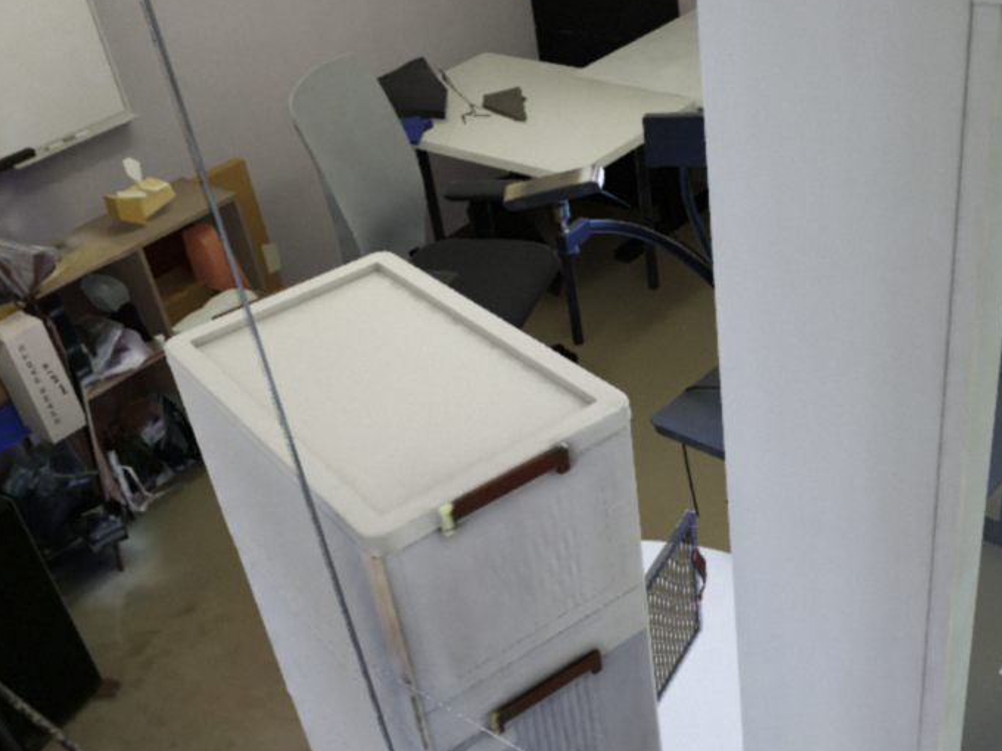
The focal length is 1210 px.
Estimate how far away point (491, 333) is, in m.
1.27
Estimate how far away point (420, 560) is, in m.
1.06
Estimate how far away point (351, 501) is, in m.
1.06
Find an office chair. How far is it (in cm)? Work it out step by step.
Pixel: (514, 289)
Opposite edges: (288, 112), (537, 301)
Apparent size = √((537 − 288)² + (301 − 112)²) = 313 px
Actual size ≈ 83.2 cm
Distance = focal length × actual size / apparent size = 1210 × 83.2 / 313 = 321.6 cm
